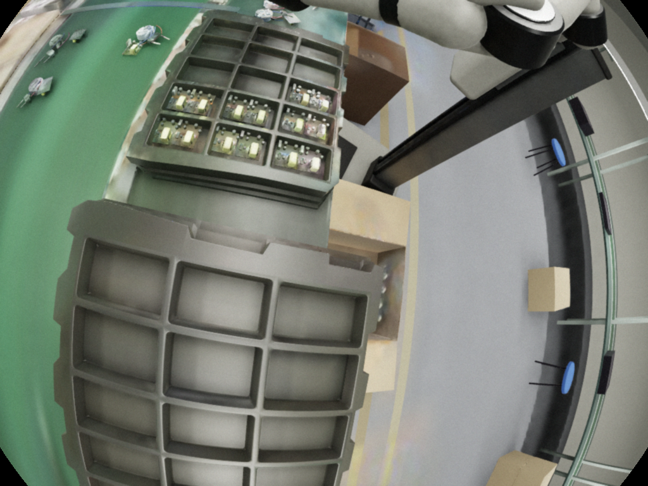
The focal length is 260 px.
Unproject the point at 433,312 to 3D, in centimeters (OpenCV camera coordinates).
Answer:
(65.6, 42.0, 145.7)

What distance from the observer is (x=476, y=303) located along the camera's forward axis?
1624 mm

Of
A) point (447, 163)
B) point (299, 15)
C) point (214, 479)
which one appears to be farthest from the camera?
point (447, 163)

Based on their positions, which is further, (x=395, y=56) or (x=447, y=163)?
(x=447, y=163)

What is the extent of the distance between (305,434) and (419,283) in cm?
132.9

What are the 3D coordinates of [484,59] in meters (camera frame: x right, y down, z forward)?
(0.354, -0.405, 0.406)

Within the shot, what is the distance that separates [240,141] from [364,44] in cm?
103.2

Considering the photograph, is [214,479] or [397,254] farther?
[397,254]

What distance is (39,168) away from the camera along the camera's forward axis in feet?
0.874

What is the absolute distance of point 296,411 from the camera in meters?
0.229

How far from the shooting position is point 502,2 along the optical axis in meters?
0.121

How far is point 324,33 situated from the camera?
0.537 m

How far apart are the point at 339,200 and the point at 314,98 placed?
553 mm

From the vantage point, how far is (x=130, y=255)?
8.40 inches

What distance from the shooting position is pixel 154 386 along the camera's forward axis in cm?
19.5

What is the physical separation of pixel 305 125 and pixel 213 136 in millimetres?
163

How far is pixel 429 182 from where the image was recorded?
5.248ft
